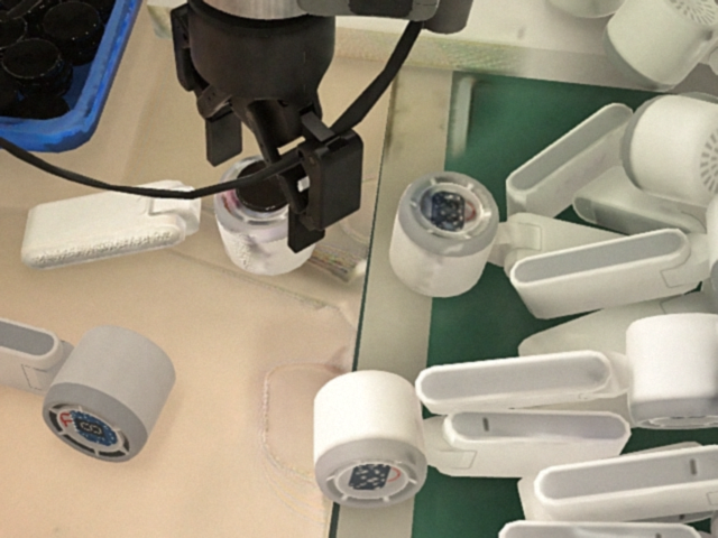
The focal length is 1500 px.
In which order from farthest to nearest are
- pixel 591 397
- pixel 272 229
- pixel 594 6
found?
pixel 594 6
pixel 272 229
pixel 591 397

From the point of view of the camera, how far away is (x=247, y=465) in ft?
2.670

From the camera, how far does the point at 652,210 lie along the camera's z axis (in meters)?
0.877

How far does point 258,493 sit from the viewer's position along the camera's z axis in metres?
0.803

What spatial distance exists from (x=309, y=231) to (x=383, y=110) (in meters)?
0.164

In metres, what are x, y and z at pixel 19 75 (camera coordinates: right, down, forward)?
(-0.214, -0.122, 0.948)

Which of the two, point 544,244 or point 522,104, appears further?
point 522,104

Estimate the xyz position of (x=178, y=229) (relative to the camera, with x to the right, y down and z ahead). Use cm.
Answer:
(-10.4, -2.3, 86.9)

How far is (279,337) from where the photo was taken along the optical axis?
2.840 feet

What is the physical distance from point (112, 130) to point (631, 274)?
13.75 inches

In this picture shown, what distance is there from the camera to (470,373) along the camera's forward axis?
0.777 meters

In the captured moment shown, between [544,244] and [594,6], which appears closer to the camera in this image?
[544,244]

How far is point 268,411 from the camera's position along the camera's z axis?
83.5 centimetres

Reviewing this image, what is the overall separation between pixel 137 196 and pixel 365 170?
148 mm

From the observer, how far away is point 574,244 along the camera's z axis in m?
0.877

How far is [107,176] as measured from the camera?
93.9 cm

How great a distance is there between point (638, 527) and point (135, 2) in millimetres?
478
